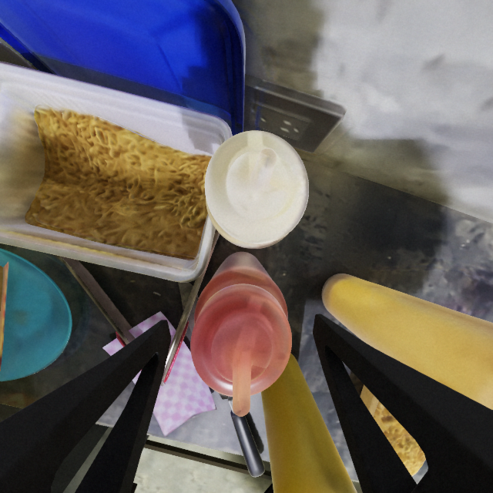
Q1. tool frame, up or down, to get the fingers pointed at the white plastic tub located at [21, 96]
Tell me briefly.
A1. It's up.

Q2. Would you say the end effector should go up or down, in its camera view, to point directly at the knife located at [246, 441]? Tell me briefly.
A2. Looks like down.

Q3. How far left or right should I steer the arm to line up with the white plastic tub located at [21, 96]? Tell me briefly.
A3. About 24.1 centimetres to the left.

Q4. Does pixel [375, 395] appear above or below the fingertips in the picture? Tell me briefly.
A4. In the picture, pixel [375, 395] is below the fingertips.

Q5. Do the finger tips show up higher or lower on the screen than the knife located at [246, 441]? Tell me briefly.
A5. The finger tips are higher in the picture.

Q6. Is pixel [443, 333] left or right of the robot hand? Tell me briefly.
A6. Should be right.

